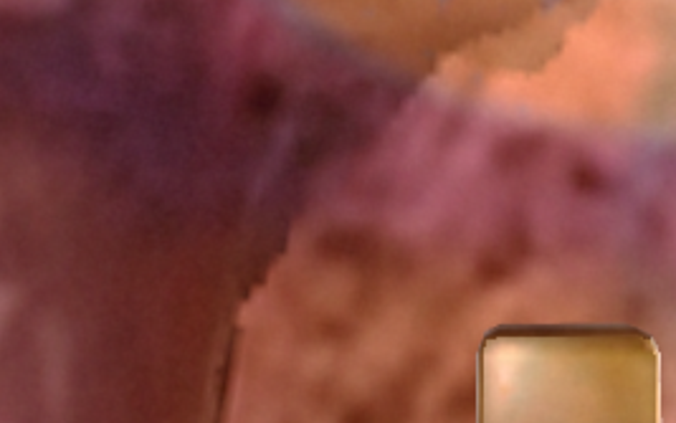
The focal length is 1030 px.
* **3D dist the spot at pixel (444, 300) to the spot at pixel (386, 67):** 0.040 m
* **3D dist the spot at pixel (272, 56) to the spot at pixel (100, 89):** 0.029 m
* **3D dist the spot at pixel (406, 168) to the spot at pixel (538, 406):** 0.062 m
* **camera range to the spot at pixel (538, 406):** 0.118 m
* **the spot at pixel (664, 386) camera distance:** 0.162 m
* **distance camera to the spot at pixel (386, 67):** 0.172 m
